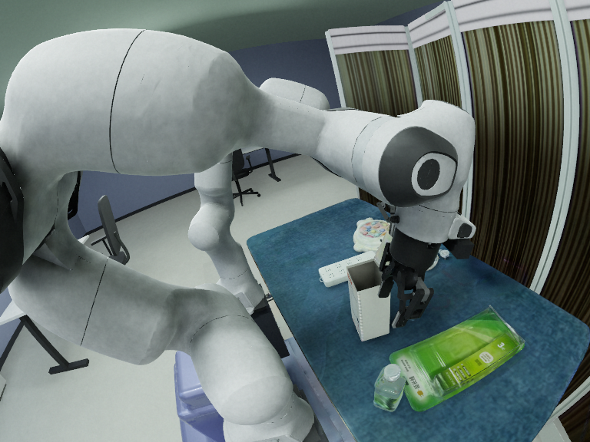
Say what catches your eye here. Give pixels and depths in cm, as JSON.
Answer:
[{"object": "clear water bottle", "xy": [388, 393], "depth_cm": 39.2}, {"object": "green plastic blister package", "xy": [475, 342], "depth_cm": 47.7}]

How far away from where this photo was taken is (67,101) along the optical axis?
9.1cm

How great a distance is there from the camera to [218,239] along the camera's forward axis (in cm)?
67.5

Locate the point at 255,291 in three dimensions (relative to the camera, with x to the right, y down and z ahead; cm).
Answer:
(-13.9, 24.6, 86.3)

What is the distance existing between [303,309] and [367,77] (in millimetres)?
1285

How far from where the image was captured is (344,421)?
1.463ft

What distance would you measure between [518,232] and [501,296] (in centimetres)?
41.0

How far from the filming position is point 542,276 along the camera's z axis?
0.694 meters

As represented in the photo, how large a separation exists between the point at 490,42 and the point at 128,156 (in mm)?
1180

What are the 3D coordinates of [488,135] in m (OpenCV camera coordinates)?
(0.832, -0.369, 0.834)

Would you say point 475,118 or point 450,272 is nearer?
point 450,272

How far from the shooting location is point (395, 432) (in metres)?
0.387

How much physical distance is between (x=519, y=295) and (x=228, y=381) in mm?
871

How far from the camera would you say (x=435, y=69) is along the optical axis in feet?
3.424

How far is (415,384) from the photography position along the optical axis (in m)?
0.477

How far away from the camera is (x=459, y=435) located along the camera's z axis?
323 mm

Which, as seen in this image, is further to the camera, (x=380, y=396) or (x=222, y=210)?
(x=222, y=210)

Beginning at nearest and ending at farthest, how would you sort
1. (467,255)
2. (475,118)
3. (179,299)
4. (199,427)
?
(179,299)
(467,255)
(199,427)
(475,118)
